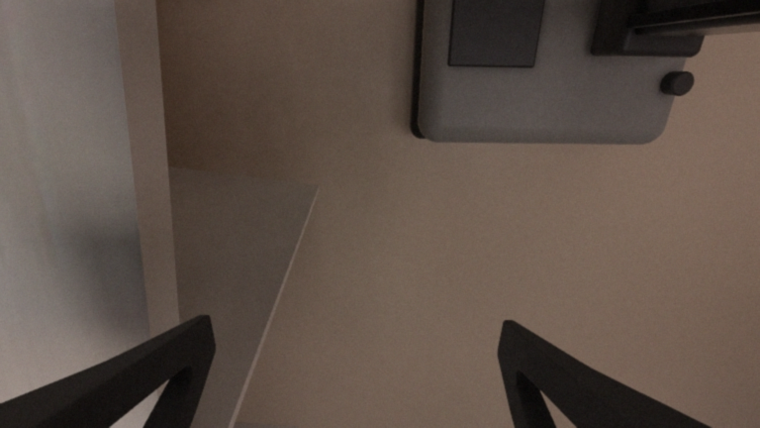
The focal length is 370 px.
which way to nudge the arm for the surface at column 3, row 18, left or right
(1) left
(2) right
(1)

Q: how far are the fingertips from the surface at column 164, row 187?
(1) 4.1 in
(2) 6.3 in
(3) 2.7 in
(1)

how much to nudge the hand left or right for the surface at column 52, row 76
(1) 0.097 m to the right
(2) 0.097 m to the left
(2)

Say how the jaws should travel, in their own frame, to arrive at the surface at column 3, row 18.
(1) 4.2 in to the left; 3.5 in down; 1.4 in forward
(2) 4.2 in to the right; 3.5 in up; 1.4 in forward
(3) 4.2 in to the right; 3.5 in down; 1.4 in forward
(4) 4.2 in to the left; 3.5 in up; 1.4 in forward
(4)

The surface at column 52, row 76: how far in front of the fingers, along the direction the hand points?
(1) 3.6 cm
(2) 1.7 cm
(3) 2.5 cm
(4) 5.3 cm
(1)

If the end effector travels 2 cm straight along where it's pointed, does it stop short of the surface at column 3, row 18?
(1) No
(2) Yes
(2)

